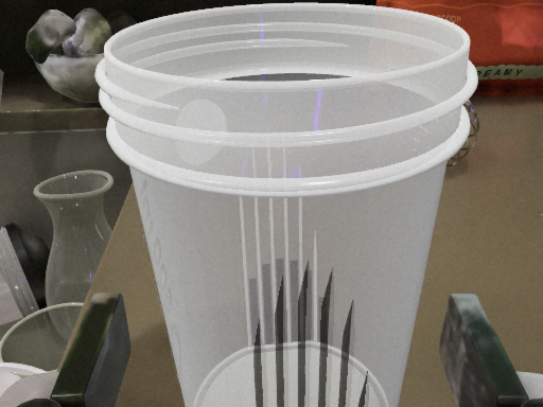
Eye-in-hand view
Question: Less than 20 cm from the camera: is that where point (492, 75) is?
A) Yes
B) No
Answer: B)

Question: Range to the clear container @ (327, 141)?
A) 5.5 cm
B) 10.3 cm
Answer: B)

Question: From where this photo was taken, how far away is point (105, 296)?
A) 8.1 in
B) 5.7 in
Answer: B)

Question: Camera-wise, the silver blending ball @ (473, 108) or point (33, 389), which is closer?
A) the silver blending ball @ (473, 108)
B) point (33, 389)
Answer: B)

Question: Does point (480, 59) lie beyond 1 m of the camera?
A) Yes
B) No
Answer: B)

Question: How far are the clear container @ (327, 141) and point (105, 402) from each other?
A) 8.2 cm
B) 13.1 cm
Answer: A)

